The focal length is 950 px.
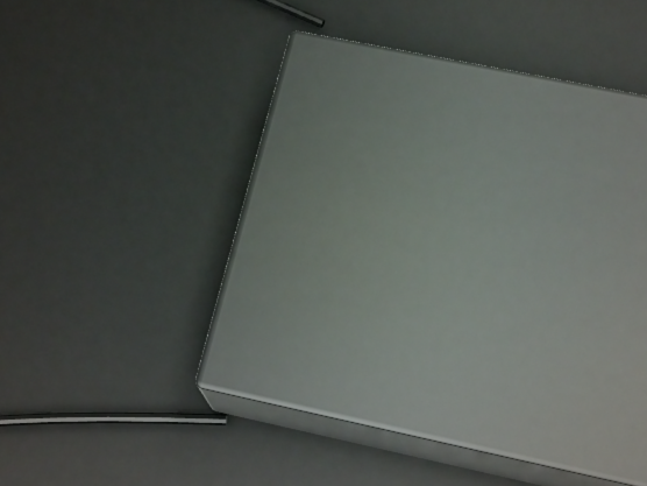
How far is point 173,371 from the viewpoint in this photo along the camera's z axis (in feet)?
1.918

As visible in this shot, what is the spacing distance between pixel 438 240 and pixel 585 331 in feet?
0.310

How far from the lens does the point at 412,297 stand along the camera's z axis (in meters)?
0.527

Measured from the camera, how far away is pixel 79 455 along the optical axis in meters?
0.567

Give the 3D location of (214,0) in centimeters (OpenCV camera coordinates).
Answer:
(-7.8, -17.4, 67.8)

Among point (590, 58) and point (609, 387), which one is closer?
point (609, 387)

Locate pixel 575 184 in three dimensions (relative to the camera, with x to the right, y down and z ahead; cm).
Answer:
(14.6, -3.4, 55.0)

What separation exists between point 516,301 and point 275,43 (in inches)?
10.33

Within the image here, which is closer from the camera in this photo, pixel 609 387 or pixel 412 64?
pixel 609 387

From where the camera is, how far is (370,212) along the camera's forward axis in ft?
1.787

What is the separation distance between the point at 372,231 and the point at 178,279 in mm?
140

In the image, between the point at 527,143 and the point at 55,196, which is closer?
the point at 527,143

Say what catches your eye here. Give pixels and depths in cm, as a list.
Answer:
- wire (100, 416): 56.8 cm
- grey box (441, 323): 52.2 cm

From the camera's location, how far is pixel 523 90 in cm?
57.2

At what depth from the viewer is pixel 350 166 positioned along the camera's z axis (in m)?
0.555

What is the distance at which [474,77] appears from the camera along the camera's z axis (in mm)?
575

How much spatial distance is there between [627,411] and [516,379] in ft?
0.197

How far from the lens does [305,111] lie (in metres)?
0.568
